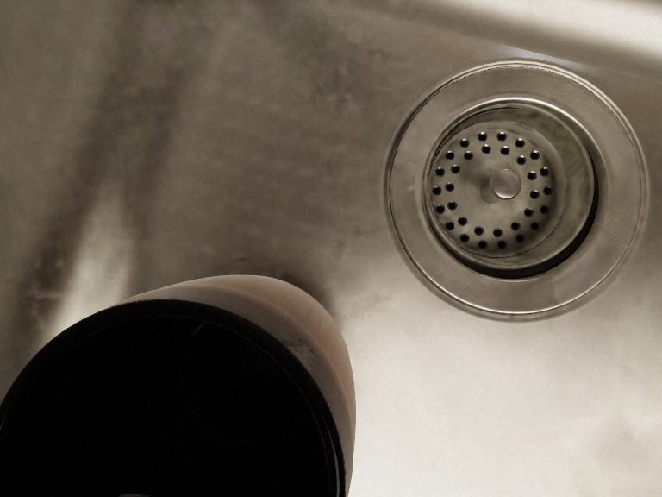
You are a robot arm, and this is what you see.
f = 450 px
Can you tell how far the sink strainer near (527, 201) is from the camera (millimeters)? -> 233 mm
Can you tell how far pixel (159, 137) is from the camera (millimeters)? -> 213 mm
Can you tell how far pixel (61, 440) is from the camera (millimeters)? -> 131 mm
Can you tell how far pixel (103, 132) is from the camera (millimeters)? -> 201 mm
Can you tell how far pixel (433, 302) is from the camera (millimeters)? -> 207 mm
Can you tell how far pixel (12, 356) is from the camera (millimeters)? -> 192 mm
